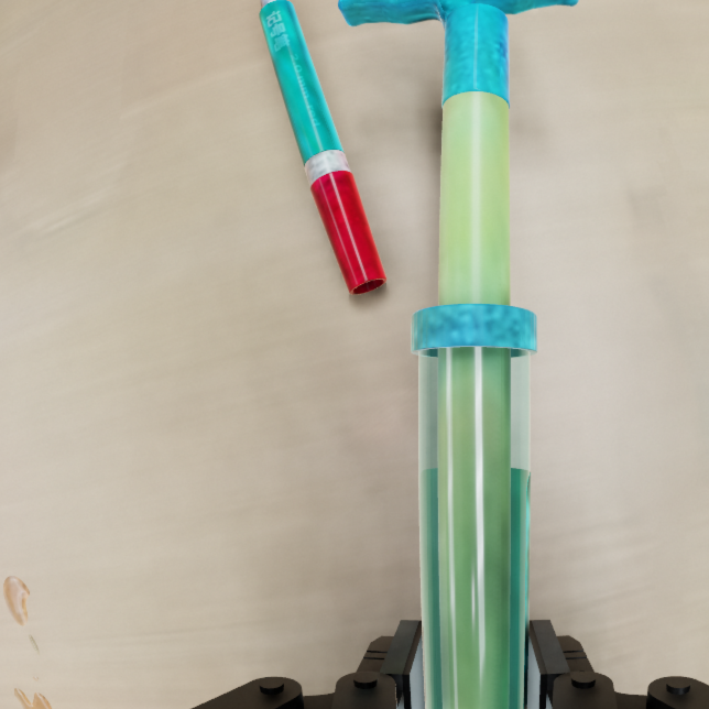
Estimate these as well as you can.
- Find the depth of the point at x=374, y=661. Give it in centimetres.
- ~12 centimeters
- i need the depth for the point at x=306, y=628
Give it in centimetres.
- ~20 centimeters
- The point at x=621, y=533 is less than 8 centimeters from camera, true? (yes/no)
- no
- Would the point at x=465, y=198 be farther from the viewpoint than the point at x=619, y=657? (yes/no)
- no
- Kindly provide the distance between the point at x=226, y=437 and the point at x=619, y=657. Give it in centimetres.
- ~17 centimeters
- Based on this photo, what's the distance between the point at x=621, y=533 and the point at x=620, y=42 in centimetres?
- ~20 centimeters
- Please verify whether the lens is less than 44 centimeters from the point at x=226, y=437. (yes/no)
- yes
